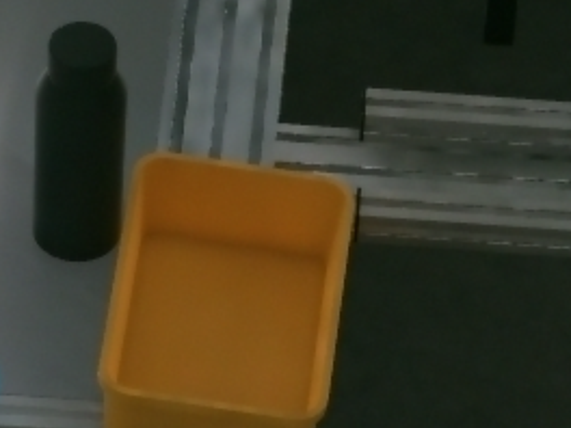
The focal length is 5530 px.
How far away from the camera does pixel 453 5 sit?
5432mm

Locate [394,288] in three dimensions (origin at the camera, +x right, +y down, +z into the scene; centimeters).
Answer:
(10.2, 7.0, 516.2)

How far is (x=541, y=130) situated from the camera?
164.56 inches

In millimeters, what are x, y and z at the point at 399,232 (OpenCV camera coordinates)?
(85, 14, 4123)

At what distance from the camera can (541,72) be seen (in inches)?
211.53

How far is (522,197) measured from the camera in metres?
4.173

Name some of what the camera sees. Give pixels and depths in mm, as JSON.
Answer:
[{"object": "orange tub", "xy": [236, 375], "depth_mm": 4027}, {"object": "dark flask", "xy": [72, 111], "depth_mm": 3984}]

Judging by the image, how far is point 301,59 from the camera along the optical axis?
17.615ft

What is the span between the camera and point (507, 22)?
537.2 cm

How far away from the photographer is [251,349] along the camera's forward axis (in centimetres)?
404.6

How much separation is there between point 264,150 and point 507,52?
122.2 centimetres

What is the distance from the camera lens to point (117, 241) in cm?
410.6

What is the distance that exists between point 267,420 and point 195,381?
0.407 feet
